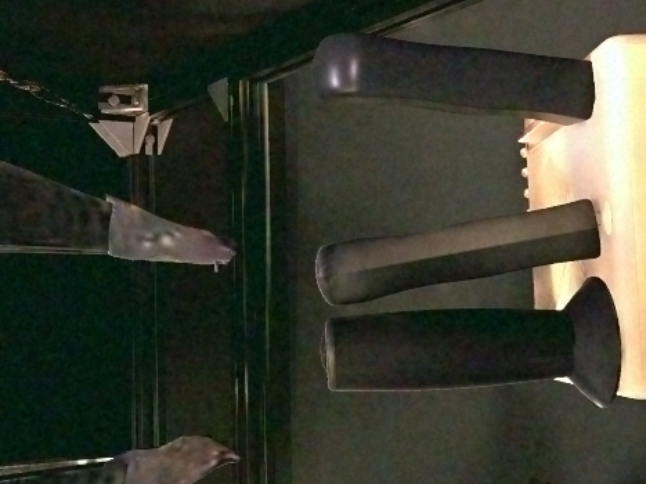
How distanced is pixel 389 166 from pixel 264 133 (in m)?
0.124

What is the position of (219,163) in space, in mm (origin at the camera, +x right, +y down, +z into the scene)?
(-70, -53, 593)

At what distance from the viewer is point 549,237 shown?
0.167 m

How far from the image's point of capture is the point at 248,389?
0.521 m

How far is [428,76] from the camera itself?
167mm

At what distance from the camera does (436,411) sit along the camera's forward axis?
405mm

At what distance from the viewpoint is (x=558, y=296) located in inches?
7.84

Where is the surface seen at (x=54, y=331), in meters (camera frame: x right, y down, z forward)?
(-0.196, 0.065, 0.643)

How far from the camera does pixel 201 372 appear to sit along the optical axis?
614 millimetres

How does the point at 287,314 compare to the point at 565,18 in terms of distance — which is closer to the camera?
the point at 565,18

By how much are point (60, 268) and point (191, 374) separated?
0.414 ft

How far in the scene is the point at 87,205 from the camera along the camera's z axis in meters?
0.199

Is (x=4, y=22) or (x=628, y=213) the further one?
(x=4, y=22)

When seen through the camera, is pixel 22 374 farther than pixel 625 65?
Yes

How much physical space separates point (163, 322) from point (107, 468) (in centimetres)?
47.9

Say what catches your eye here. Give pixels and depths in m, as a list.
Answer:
- black handled knife (403, 69): 0.166 m
- toy sharpening steel (412, 349): 0.164 m

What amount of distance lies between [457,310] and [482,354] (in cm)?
1.1

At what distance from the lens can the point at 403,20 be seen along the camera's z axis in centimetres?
42.2
